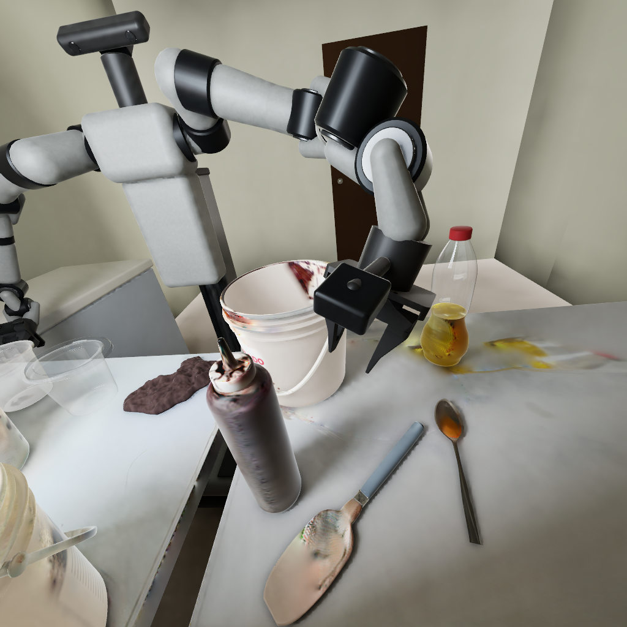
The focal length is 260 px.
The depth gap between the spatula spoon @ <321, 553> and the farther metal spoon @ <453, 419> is 11 centimeters.
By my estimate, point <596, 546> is 25 centimeters from the camera.
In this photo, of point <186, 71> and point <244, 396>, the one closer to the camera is point <244, 396>.
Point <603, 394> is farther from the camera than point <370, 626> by 16 centimeters.
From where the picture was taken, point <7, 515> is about 18 centimeters away.
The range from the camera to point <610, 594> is 23 centimeters.
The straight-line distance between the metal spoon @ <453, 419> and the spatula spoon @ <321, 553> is 24 centimeters.
